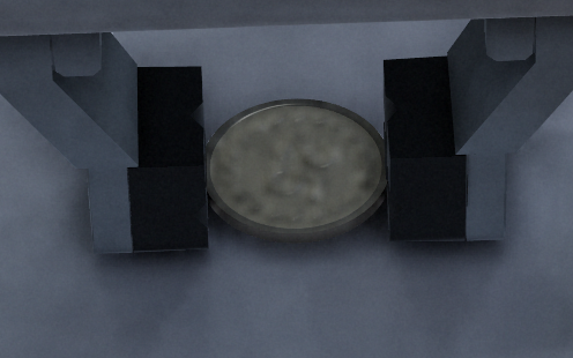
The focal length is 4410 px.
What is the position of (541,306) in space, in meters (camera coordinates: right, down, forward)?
(0.031, 0.016, 0.545)

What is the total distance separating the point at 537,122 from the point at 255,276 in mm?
42

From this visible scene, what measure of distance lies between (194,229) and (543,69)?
0.05m

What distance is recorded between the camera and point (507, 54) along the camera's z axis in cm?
52.6

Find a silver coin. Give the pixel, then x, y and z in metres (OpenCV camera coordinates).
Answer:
(274,146), at (-0.002, -0.004, 0.563)

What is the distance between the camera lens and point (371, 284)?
54.9cm

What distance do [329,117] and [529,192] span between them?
28 mm

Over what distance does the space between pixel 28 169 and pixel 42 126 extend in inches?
1.26

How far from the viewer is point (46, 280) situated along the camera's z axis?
550 millimetres

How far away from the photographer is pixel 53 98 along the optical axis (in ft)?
1.74

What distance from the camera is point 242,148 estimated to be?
563 millimetres

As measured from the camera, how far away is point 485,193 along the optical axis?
545 millimetres

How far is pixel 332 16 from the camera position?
20.12 inches

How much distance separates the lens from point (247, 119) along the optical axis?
0.57 m

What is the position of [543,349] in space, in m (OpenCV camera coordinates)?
(0.031, 0.021, 0.539)
